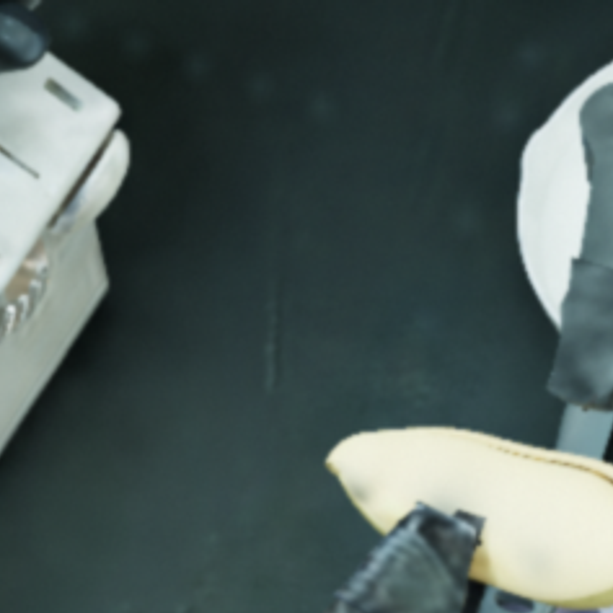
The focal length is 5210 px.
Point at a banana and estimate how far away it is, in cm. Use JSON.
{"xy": [528, 552], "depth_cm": 113.1}
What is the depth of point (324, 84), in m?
1.563
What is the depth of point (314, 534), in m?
1.471
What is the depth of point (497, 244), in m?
1.526
